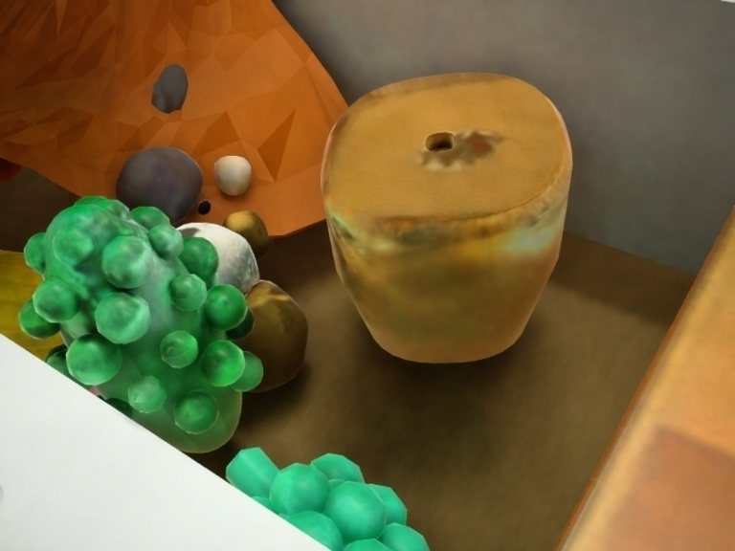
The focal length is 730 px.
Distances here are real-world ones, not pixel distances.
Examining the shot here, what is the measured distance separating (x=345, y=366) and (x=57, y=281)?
93 mm

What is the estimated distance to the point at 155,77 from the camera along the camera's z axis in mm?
204

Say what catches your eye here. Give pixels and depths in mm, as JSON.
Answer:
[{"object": "yellow-brown toy food", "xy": [473, 171], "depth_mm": 158}]

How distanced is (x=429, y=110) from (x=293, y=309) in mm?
63

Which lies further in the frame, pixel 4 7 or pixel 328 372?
pixel 328 372

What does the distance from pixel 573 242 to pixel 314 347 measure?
0.09 metres

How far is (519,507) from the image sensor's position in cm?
17.5

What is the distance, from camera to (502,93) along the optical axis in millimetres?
176

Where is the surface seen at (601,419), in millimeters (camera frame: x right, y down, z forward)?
(59, 37, 187)

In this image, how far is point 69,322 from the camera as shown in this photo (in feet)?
0.47

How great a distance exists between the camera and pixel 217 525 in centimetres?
7.1

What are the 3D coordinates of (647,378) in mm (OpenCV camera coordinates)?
(29, 11, 77)

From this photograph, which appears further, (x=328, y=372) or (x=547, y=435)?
(x=328, y=372)

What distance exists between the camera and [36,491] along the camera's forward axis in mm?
76

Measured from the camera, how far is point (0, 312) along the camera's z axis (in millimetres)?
192

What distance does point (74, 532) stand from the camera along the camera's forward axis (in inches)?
2.84

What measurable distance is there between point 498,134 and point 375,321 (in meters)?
0.05

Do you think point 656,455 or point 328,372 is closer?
point 656,455
